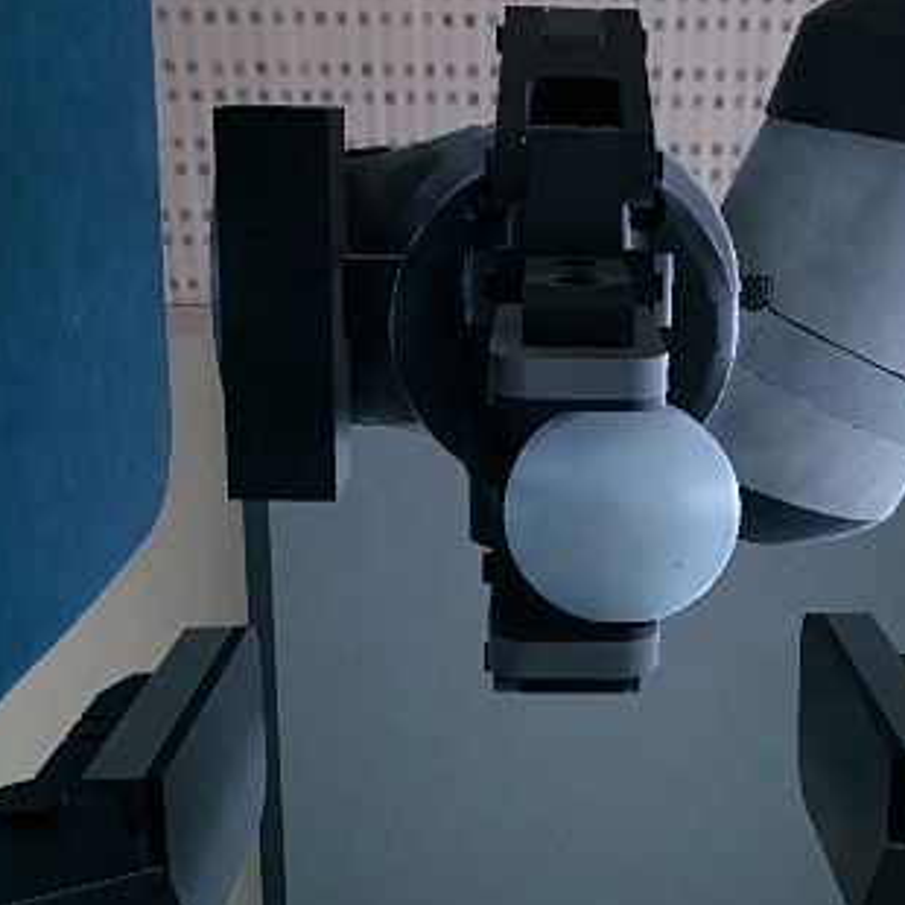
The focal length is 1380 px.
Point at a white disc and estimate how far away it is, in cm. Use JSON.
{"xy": [629, 506], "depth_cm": 17.0}
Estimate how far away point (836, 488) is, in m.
0.412
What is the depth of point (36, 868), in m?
0.097
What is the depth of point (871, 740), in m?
0.122
